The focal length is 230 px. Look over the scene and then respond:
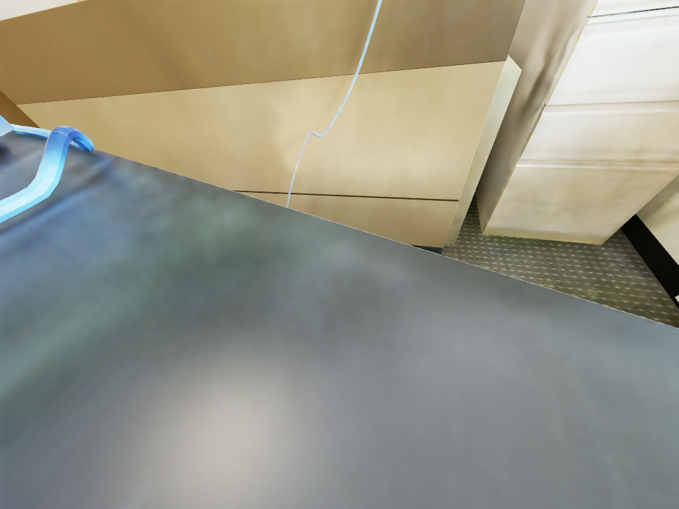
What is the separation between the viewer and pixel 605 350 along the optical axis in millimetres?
35

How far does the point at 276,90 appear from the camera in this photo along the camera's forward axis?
545 mm

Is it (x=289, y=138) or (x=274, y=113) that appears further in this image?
(x=289, y=138)

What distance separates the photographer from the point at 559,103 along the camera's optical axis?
55.9cm

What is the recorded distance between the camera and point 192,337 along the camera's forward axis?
45 mm

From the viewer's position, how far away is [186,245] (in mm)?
63

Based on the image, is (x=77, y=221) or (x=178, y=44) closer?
(x=77, y=221)

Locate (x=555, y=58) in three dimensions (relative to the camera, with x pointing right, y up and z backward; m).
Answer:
(0.522, 0.474, -0.555)

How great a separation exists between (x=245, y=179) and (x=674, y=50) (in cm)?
104.8

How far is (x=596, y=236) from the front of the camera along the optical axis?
797 millimetres

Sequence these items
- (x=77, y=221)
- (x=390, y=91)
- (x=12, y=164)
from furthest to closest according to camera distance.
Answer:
(x=390, y=91)
(x=12, y=164)
(x=77, y=221)

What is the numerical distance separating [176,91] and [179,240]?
0.79m

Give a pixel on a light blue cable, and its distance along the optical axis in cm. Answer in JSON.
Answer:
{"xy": [51, 180], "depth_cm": 8.6}

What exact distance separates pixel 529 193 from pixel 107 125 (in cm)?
138.5

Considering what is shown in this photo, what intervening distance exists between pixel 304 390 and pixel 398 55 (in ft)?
1.94

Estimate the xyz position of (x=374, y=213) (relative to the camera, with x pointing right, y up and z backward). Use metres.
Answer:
(0.116, 0.138, -0.762)

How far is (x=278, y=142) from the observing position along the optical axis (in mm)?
646

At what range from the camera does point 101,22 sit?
52.0cm
